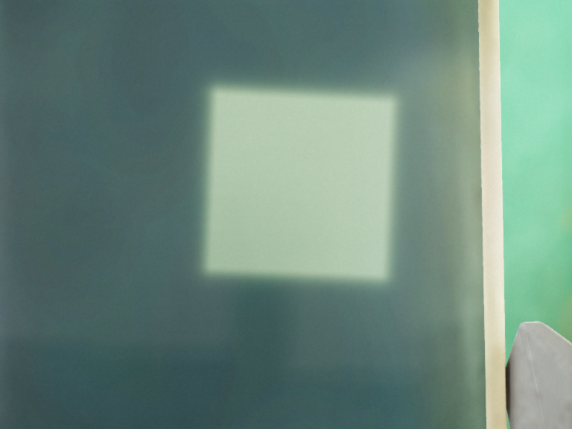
distance from camera to the surface at (173, 89)? Reply in plain English.
The surface at (173, 89) sits 9cm from the camera.
Guess how far the surface at (62, 324) is from the lens. Reply in plain English.
Measured from the camera, the surface at (62, 324) is 9cm away.
How far into the scene is the surface at (303, 45), counting from the camera? Reply in plain English.
The surface at (303, 45) is at a depth of 9cm.
What depth does the camera see the surface at (395, 143) at? Reply in plain English.
The distance between the lens and the surface at (395, 143) is 9cm.
I'd like the distance from the camera to the surface at (513, 388). Reply in plain English.
The surface at (513, 388) appears at a camera distance of 9cm.
